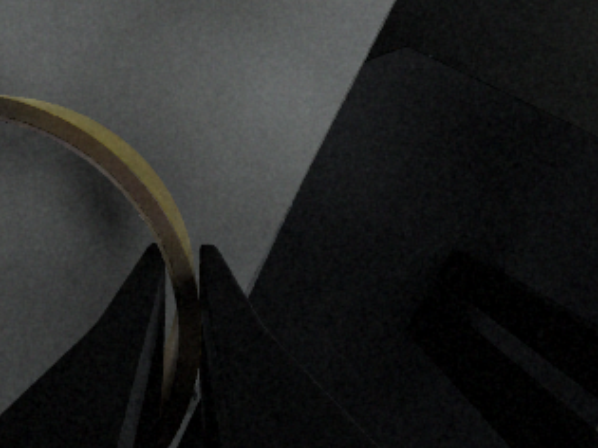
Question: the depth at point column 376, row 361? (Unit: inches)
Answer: ~34.3 in

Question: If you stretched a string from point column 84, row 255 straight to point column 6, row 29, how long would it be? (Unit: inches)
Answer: ~3.0 in

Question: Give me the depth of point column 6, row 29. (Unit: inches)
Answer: ~5.4 in

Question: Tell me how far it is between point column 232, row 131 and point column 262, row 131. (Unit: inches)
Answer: ~0.4 in

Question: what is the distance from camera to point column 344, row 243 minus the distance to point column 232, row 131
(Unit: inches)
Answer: ~25.8 in

